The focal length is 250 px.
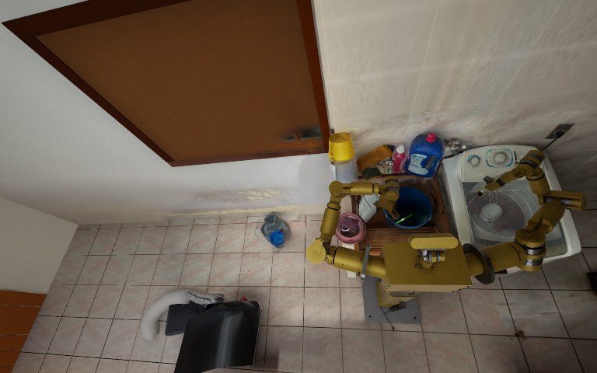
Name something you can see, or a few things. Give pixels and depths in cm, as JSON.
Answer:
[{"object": "curved white tube", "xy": [197, 302], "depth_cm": 241.8}, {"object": "yellow container", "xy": [340, 145], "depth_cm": 143.8}, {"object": "black boxy container", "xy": [224, 335], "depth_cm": 195.4}, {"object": "large worn yellow sponge", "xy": [385, 150], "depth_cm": 156.3}, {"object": "large blue detergent jug", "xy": [414, 163], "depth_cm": 156.7}, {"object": "pink plastic bowl", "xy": [363, 226], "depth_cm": 153.8}]

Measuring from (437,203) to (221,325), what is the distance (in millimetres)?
1821

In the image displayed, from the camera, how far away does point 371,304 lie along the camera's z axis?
7.159 ft

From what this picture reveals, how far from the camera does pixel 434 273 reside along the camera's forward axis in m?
1.009

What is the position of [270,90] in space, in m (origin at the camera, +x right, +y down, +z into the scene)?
(-0.143, -0.483, 1.268)

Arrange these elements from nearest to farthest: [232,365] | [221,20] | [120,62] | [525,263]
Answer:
[221,20] < [525,263] < [120,62] < [232,365]

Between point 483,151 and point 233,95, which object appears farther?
point 483,151

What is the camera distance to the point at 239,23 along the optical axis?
3.232ft

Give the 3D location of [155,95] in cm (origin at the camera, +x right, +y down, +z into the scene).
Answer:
(-74.6, -47.8, 131.9)

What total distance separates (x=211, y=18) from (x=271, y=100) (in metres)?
0.451

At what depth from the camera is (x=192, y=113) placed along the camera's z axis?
1431 millimetres

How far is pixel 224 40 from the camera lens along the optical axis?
1048 millimetres

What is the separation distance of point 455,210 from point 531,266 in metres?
0.504

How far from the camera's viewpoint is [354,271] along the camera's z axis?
1.152 m

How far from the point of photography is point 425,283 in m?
0.999

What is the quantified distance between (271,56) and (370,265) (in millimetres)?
1019

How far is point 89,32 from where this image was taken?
103.4cm

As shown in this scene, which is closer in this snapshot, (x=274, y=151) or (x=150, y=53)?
(x=150, y=53)
